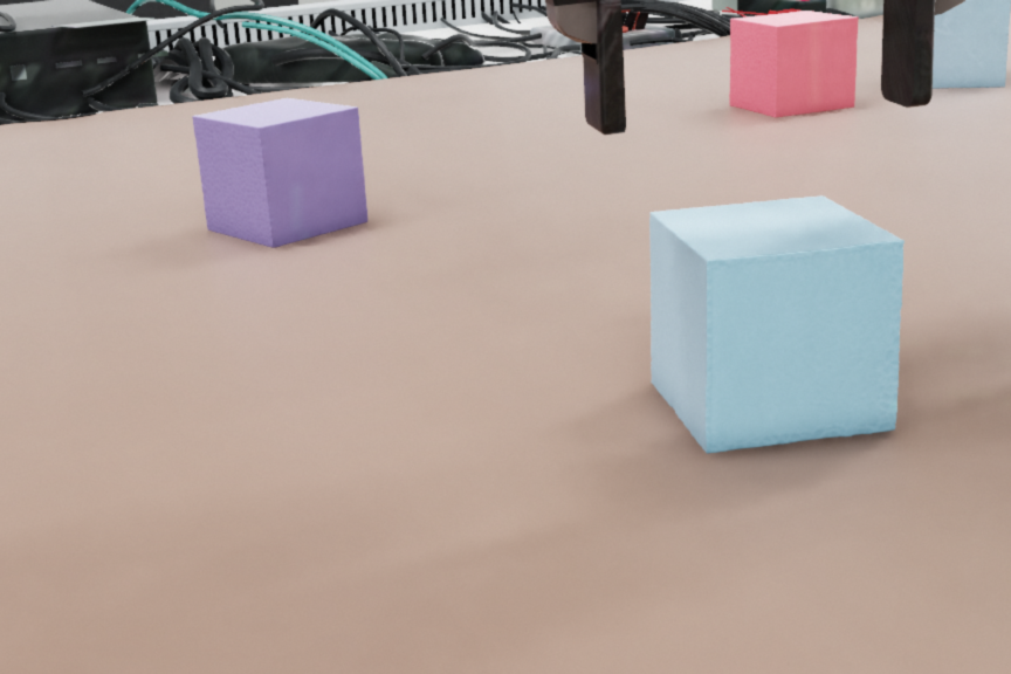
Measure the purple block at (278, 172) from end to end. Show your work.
Physical size ≈ 8.3 cm
Opposite edges: (201, 183), (362, 161)
Size in the image = √((362 − 201)² + (183 − 161)²) = 162 px
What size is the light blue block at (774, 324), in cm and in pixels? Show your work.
Physical size ≈ 8.0 cm
Opposite edges: (650, 325), (899, 323)
Size in the image = √((899 − 650)² + (325 − 323)²) = 249 px
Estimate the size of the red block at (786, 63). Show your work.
Physical size ≈ 8.4 cm
Opposite edges: (730, 63), (856, 65)
Size in the image = √((856 − 730)² + (65 − 63)²) = 126 px
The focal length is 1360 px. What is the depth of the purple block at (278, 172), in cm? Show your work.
Depth = focal length × physical size ÷ size in the image = 1360 × 8.3 ÷ 162 = 69.7 cm
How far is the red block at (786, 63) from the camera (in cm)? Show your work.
Depth = focal length × physical size ÷ size in the image = 1360 × 8.4 ÷ 126 = 90.7 cm
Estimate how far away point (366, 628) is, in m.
0.323
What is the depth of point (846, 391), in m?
0.403
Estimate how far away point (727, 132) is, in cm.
85.8
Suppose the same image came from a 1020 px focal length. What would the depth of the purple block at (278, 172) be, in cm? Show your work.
Depth = focal length × physical size ÷ size in the image = 1020 × 8.3 ÷ 162 = 52.3 cm
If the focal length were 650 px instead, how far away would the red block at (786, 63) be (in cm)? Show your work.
Depth = focal length × physical size ÷ size in the image = 650 × 8.4 ÷ 126 = 43.3 cm
